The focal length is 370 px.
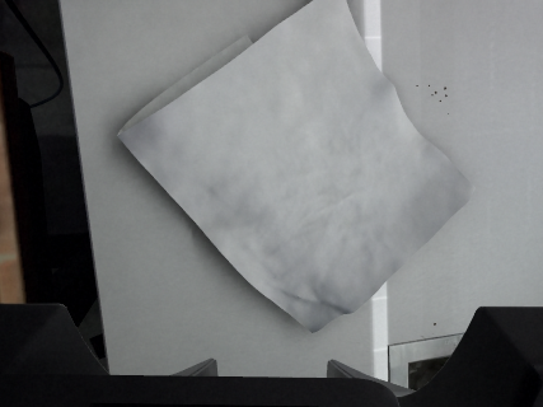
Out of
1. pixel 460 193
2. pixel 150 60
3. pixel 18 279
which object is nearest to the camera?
pixel 150 60

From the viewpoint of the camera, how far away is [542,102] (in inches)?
11.58

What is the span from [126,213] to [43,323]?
20.6 centimetres

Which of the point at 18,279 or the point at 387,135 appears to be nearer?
the point at 387,135

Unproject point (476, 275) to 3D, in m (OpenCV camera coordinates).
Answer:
(0.163, 0.057, 0.300)

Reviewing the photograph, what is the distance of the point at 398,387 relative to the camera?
0.095 metres

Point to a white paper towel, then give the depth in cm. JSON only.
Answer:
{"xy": [268, 172], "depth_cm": 24.1}

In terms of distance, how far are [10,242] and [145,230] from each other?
165 millimetres

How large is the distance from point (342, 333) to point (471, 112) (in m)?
0.192

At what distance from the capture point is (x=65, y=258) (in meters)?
0.896

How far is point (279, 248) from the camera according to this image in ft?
0.804

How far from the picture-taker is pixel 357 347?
0.937 ft

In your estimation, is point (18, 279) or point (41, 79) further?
point (41, 79)

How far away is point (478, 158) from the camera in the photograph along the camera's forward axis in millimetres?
288

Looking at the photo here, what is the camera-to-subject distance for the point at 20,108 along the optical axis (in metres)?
0.343

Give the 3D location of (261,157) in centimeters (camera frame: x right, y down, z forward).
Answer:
(-0.7, -3.0, 23.9)

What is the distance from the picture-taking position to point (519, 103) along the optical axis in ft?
0.952

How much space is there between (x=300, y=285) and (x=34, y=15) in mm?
1093
